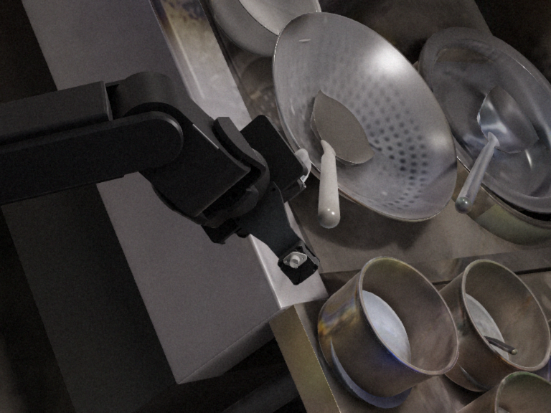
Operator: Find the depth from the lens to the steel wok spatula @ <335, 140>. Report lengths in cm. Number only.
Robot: 152
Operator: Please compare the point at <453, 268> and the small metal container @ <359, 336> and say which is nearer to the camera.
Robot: small metal container @ <359, 336>
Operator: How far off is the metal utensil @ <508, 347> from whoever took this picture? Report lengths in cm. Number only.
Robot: 131
